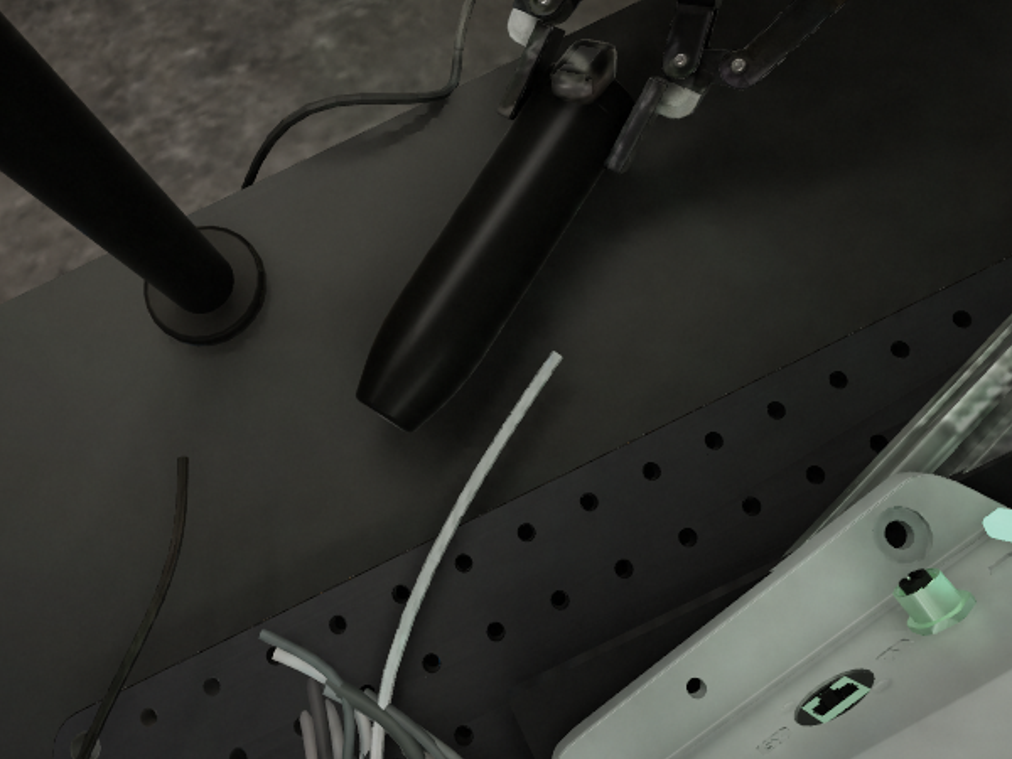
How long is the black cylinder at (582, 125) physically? 15.0 cm
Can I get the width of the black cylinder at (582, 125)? 3.8 cm
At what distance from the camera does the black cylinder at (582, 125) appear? 29.9 cm
